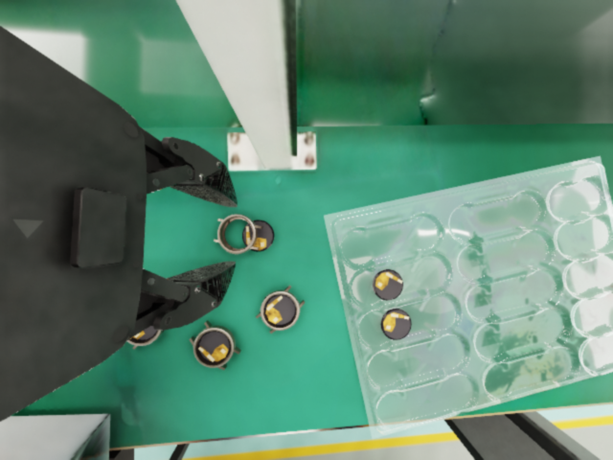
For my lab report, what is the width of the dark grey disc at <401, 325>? About 4 cm
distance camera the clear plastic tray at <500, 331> About 22 cm
